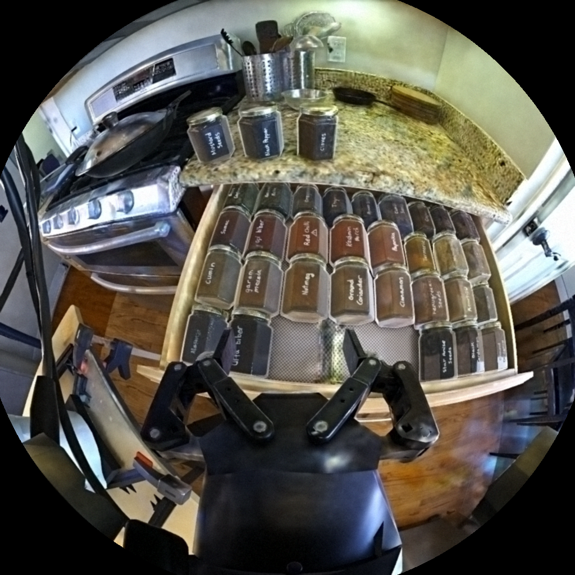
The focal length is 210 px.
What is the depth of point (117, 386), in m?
1.00
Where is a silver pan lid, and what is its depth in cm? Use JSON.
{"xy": [97, 153], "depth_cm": 23.6}
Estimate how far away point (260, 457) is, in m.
0.07
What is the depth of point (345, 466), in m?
0.06
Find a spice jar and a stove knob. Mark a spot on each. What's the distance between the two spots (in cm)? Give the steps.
Spice jar: pixel (308, 306), depth ≈ 30.9 cm
Stove knob: pixel (127, 201), depth ≈ 32.7 cm
Offset in the image plane ≈ 41.8 cm
Depth offset = 32.7 - 30.9 = 1.8 cm
Total distance = √(offset in the image plane² + depth offset²) = √(41.8² + 1.8²) = 41.8 cm
